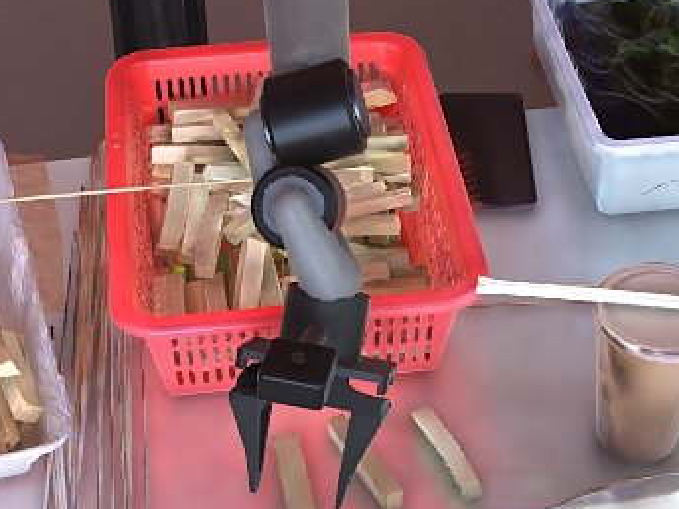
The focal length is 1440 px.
Okay, the drink cup near (636, 411) versus the white plastic bin near (604, 168): which one's closer to the camera? Tell me briefly. Should be the drink cup.
So how far away from us is pixel (573, 253) in this picture in centimeters? Tell me briefly. Around 122.2 cm.
is the camera less than 200 cm away from pixel (212, 318) yep
pixel (176, 68) vs pixel (401, 300), which is further away
Answer in a sentence. It would be pixel (176, 68).
Which object lies further away from the lens, pixel (220, 81) or pixel (660, 415)? Answer in a sentence. I'd go with pixel (220, 81).
Tell me the distance between the white plastic bin near (604, 168) and pixel (127, 196). Use centimeters. Tell me briefly. Straight line: 40.1 cm.
For this image, determine the depth of pixel (127, 196). Use centimeters. Answer in a sentence. I'd say 112.0 cm.
